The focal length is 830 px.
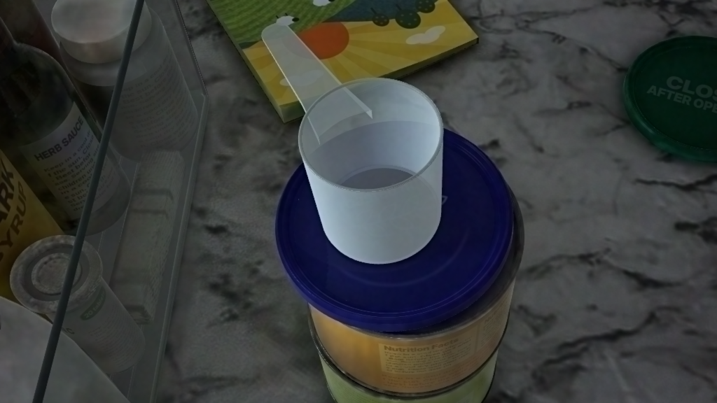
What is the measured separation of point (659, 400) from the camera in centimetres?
38.5

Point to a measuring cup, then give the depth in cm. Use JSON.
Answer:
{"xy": [386, 136], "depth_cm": 29.9}

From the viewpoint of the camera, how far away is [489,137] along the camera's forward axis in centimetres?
47.0

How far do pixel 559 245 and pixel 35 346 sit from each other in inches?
10.22

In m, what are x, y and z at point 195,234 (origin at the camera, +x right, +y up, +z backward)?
(-0.089, -0.018, -0.450)

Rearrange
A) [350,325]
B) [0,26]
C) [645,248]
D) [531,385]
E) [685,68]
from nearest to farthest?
1. [350,325]
2. [0,26]
3. [531,385]
4. [645,248]
5. [685,68]

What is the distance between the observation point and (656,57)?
0.486 m

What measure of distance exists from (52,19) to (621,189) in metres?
0.304

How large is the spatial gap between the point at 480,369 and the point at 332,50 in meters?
0.233

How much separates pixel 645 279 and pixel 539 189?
2.86 inches

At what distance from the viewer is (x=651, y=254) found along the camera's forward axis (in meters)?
0.425

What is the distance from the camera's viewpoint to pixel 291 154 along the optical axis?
1.554 ft

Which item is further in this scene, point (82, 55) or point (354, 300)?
point (82, 55)

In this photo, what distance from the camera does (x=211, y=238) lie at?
1.470 ft

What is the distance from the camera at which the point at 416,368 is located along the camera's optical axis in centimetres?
30.6

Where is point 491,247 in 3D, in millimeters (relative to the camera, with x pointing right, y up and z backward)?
(47, -16, -289)

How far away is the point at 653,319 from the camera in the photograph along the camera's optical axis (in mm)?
406

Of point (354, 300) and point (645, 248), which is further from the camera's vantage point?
point (645, 248)
